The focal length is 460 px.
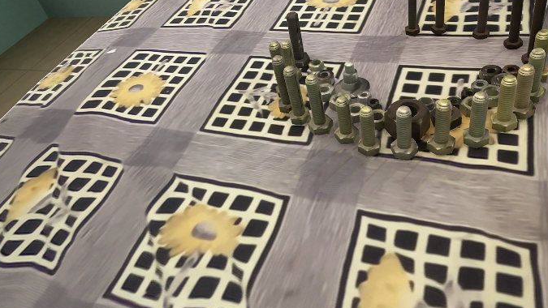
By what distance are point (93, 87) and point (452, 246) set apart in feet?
1.450

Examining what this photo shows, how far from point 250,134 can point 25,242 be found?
0.718ft

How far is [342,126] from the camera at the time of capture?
0.385m

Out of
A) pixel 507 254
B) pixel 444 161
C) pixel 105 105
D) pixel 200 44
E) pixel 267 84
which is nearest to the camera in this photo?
pixel 507 254

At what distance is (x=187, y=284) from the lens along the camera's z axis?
1.063 ft

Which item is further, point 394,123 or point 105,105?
point 105,105

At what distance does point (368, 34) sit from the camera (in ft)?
1.700

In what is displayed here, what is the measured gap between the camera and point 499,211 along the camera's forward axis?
316 mm

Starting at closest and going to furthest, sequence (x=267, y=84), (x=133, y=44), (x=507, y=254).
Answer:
(x=507, y=254) → (x=267, y=84) → (x=133, y=44)

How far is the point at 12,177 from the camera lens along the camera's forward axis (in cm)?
45.8

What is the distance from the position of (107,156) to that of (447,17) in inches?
15.46

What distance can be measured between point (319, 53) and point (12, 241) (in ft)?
1.172

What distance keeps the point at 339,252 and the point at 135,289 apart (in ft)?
0.496

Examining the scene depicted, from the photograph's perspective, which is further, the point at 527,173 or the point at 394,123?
the point at 394,123

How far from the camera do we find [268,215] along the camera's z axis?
358mm

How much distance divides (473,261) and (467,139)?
0.349 ft

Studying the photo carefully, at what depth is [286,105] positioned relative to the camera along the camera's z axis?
1.439 ft

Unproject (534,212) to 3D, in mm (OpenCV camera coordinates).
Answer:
(173, 39, 309)

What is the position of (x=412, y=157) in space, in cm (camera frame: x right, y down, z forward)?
(11.0, 0.3, 36.8)

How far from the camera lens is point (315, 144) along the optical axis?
1.320 ft

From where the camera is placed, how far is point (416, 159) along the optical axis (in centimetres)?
36.6

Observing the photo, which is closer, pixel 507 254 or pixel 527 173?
pixel 507 254

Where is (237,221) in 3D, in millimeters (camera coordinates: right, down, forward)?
(-29, 53, 358)
